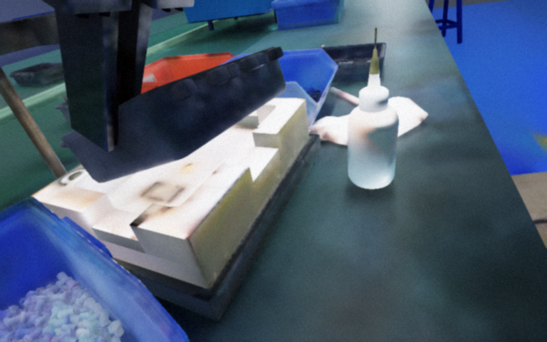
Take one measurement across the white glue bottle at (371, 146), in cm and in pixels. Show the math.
Real size ≈ 3.6 cm
Edge pixels: (347, 146), (396, 146)
Size in pixels = 396 − 347 = 49 px
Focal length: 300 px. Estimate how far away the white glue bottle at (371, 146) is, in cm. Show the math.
Distance from the camera = focal length × real size ÷ size in pixels = 300 × 3.6 ÷ 49 = 22.0 cm
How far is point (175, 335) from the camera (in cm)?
12.0
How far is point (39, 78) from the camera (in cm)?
76.2
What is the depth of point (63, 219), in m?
0.165
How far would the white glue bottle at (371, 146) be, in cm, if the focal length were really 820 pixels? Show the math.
Distance from the camera = focal length × real size ÷ size in pixels = 820 × 3.6 ÷ 49 = 60.2 cm
